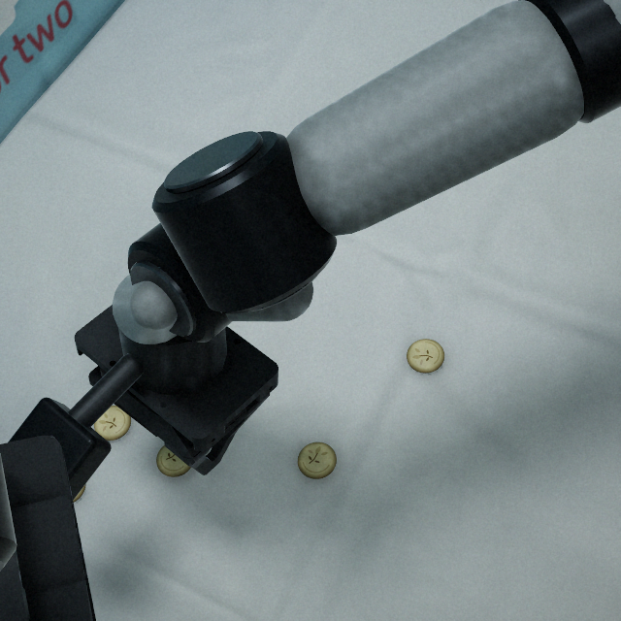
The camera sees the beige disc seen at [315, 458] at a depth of 73 cm.
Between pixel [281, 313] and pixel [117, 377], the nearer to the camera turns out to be pixel [281, 313].
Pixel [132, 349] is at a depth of 60 cm.
